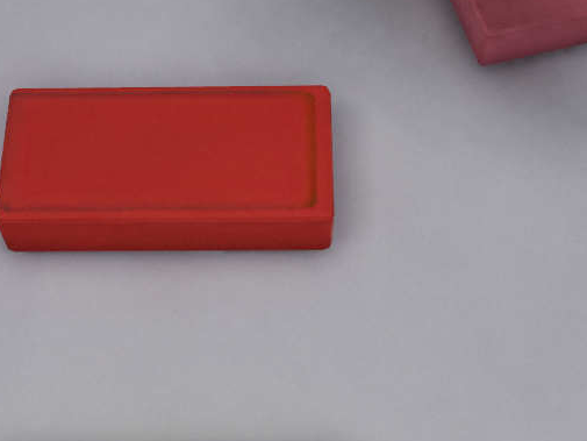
Based on the photo, the length of the red block at (206, 136) is estimated at 6.2 cm.
To grasp the red block at (206, 136), the gripper must open about 3.2 cm.
